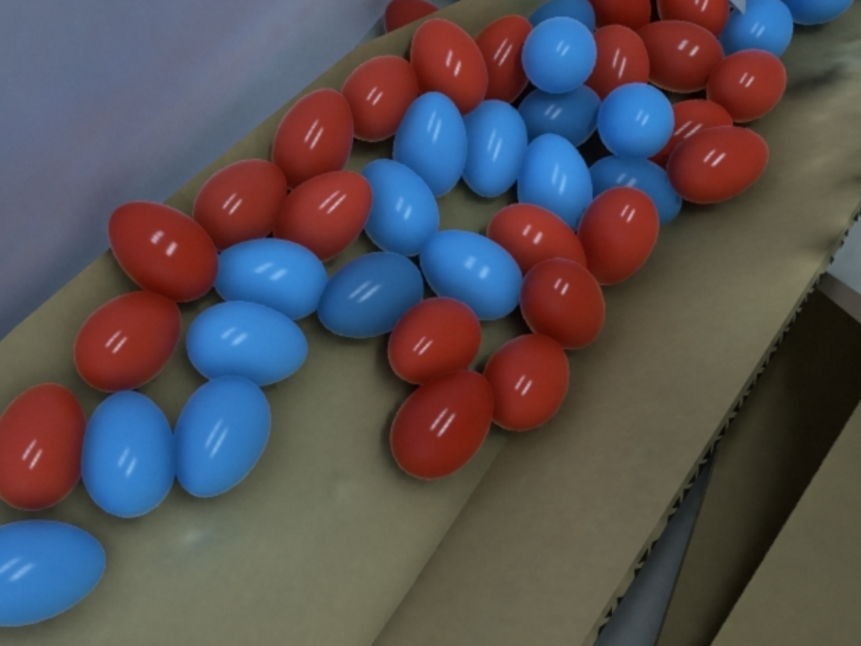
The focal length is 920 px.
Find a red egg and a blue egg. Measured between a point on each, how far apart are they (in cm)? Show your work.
Red egg: pixel (544, 373), depth: about 29.9 cm
Blue egg: pixel (244, 333), depth: about 28.8 cm
Offset in the image plane: about 9.8 cm
Depth offset = 29.9 - 28.8 = 1.1 cm
Total distance = sqrt(offset in the image plane^2 + depth offset^2) = sqrt(9.8^2 + 1.1^2) = 9.9 cm
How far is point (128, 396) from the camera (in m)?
0.279
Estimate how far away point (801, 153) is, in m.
0.357
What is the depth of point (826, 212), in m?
0.325
